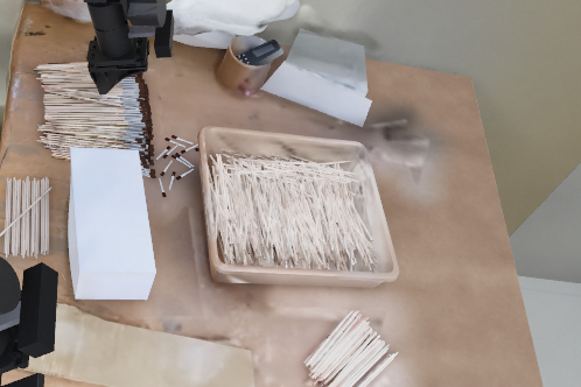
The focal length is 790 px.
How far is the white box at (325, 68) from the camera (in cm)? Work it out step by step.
Physical size ≈ 15.3 cm
Endpoints: (311, 108), (337, 38)
Apparent size = √((337 − 311)² + (108 − 38)²) = 75 px
Depth = focal length × physical size / apparent size = 790 × 15.3 / 75 = 161.2 cm
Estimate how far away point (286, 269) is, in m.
1.27
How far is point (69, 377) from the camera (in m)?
1.15
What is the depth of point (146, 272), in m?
1.18
